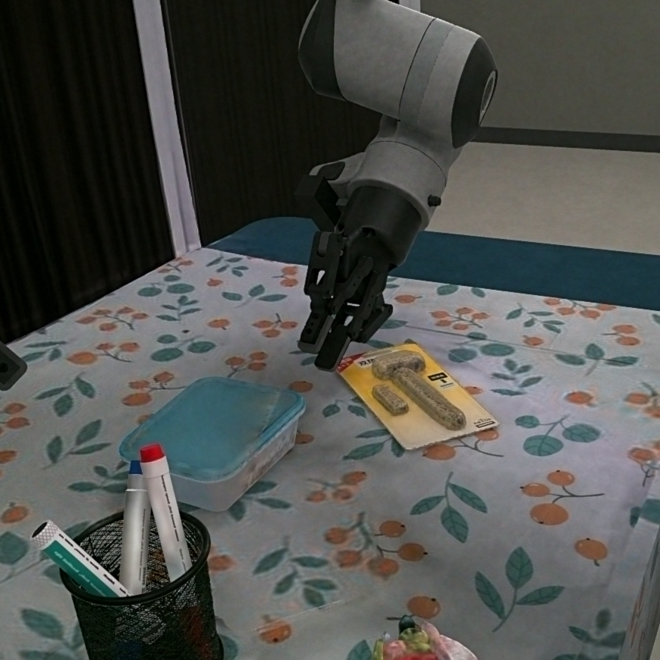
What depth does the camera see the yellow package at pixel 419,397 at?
Around 87.2 centimetres
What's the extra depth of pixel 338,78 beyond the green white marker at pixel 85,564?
Around 30.5 centimetres
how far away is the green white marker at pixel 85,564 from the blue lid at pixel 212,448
Around 22.2 centimetres
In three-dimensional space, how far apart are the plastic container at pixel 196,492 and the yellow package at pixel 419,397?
Around 24.3 centimetres
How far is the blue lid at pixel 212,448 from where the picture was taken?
Around 75.4 centimetres
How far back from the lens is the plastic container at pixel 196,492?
Around 74.0 centimetres
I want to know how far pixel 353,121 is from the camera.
Around 166.5 centimetres
